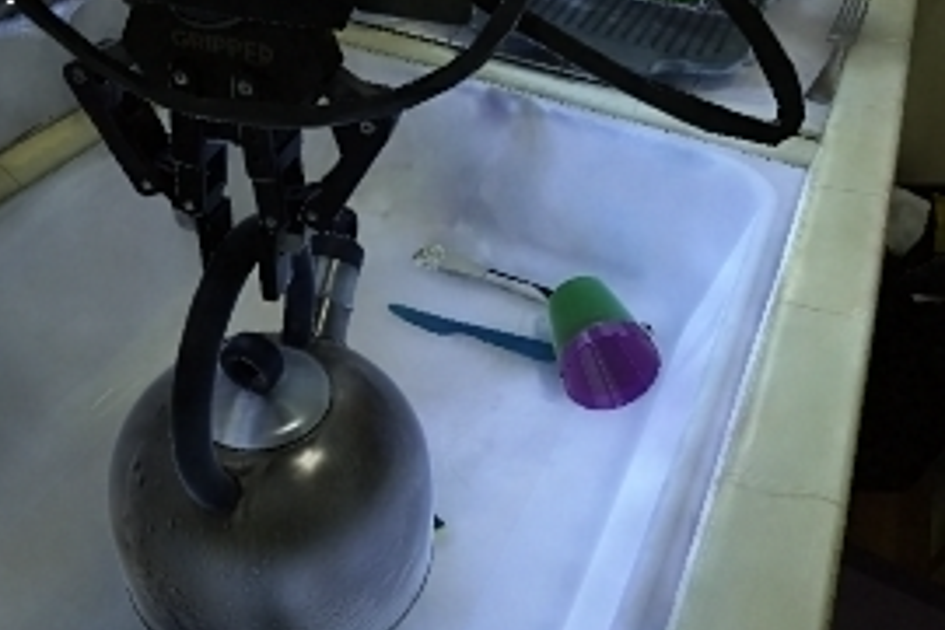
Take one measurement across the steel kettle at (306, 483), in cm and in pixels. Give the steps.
Real size ≈ 18.4 cm
Edges: (140, 394), (433, 551)
Apparent size = √((433 - 140)² + (551 - 394)²) = 332 px
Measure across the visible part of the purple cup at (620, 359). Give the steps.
Real size ≈ 7.8 cm
Edges: (564, 388), (654, 343)
Apparent size = √((654 - 564)² + (388 - 343)²) = 101 px
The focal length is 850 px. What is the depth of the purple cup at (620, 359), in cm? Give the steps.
Distance from the camera = focal length · real size / apparent size = 850 · 7.8 / 101 = 65.6 cm
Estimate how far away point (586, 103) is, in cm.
72.8
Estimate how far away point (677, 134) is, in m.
0.71
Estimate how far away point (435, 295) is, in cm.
78.2
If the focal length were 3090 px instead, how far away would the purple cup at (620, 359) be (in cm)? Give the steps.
Distance from the camera = focal length · real size / apparent size = 3090 · 7.8 / 101 = 238.6 cm
